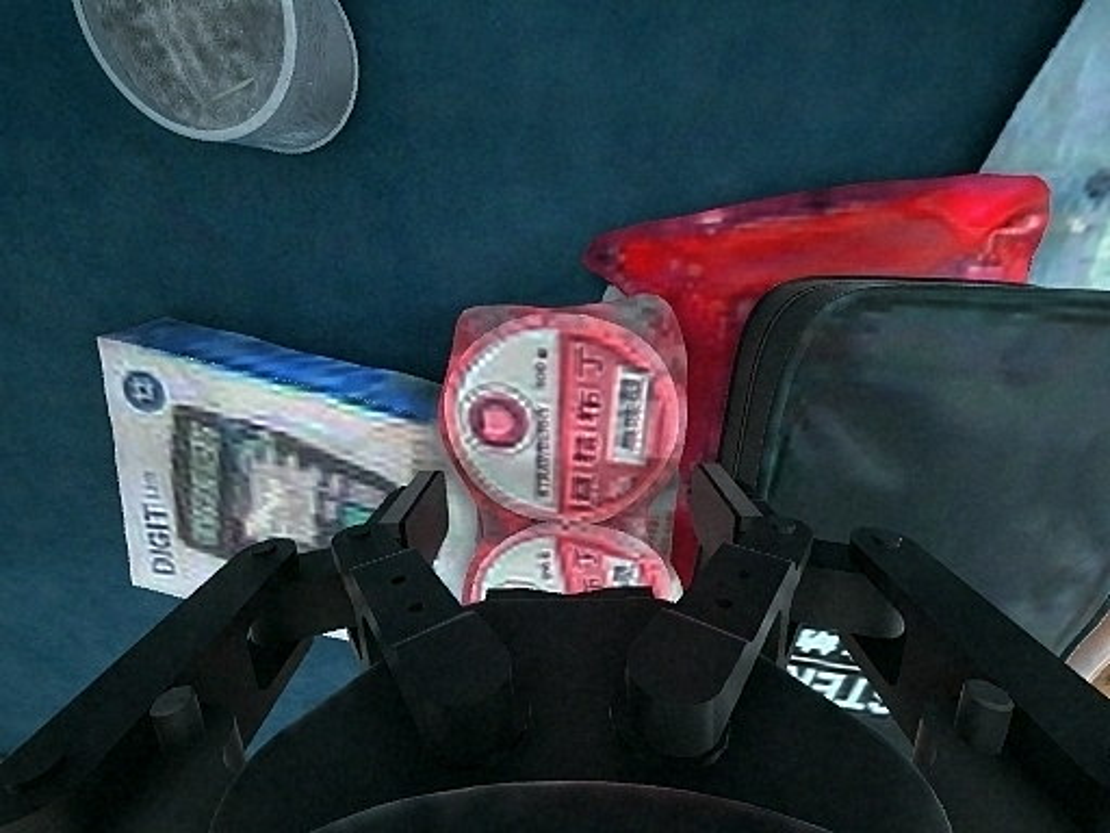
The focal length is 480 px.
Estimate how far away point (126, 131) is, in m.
0.17
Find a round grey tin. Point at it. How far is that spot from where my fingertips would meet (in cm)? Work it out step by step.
Where the fingertips would meet: at (568, 491), depth ~ 15.5 cm
Round grey tin: at (334, 42), depth ~ 14.7 cm
Ahead = object depth - fingertip depth = 14.7 - 15.5 = -0.8 cm
Right of the fingertips ~ -7.2 cm
Down from the fingertips ~ -13.9 cm
Total distance = sqrt(ahead**2 + right**2 + down**2) = sqrt((-0.8)**2 + (-7.2)**2 + (-13.9)**2) = 15.7 cm
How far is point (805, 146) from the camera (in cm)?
16.5
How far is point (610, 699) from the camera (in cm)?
6.4
